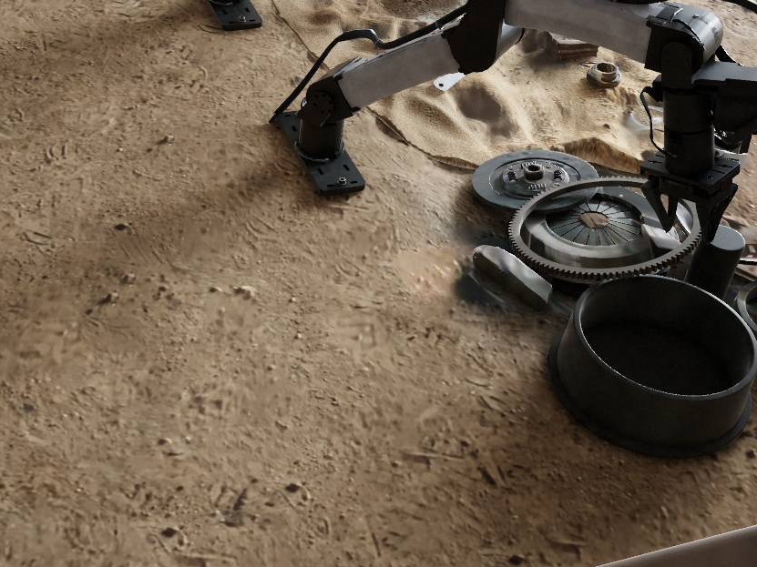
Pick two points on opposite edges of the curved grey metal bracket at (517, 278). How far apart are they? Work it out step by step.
Actual size ≈ 12.4 cm
Edges: (475, 248), (548, 300)
Size in the image = sqrt((548 - 475)^2 + (300 - 248)^2) = 90 px
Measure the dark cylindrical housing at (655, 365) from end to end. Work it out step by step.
Actual size ≈ 23.8 cm
Edges: (557, 333), (751, 397)
Size in the image = sqrt((751 - 557)^2 + (397 - 333)^2) = 204 px
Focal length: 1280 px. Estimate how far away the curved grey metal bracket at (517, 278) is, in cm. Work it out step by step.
Distance = focal length * actual size / size in the image = 1280 * 12.4 / 90 = 176.4 cm
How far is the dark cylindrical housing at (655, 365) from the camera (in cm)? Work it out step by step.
Distance = focal length * actual size / size in the image = 1280 * 23.8 / 204 = 149.3 cm
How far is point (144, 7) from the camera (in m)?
2.135
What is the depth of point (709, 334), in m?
1.604
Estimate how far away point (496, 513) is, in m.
1.397
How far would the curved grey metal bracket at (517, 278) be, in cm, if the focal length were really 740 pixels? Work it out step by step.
Distance = focal length * actual size / size in the image = 740 * 12.4 / 90 = 102.0 cm
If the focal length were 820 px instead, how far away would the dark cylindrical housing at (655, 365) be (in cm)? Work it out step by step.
Distance = focal length * actual size / size in the image = 820 * 23.8 / 204 = 95.7 cm
